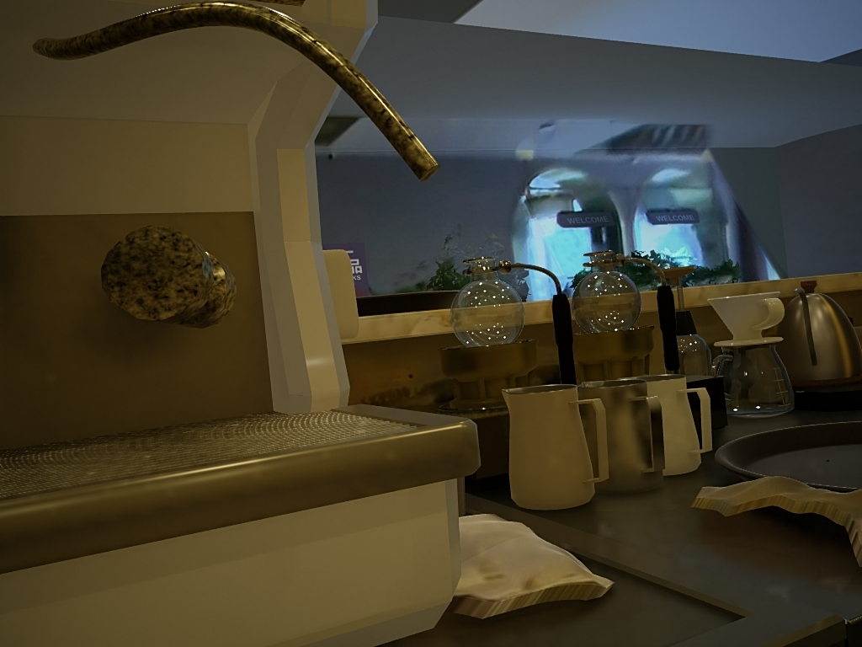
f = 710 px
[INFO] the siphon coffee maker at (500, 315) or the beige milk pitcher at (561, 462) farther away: The siphon coffee maker
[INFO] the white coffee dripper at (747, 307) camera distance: 1.093 meters
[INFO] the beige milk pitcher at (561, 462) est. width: 0.098 meters
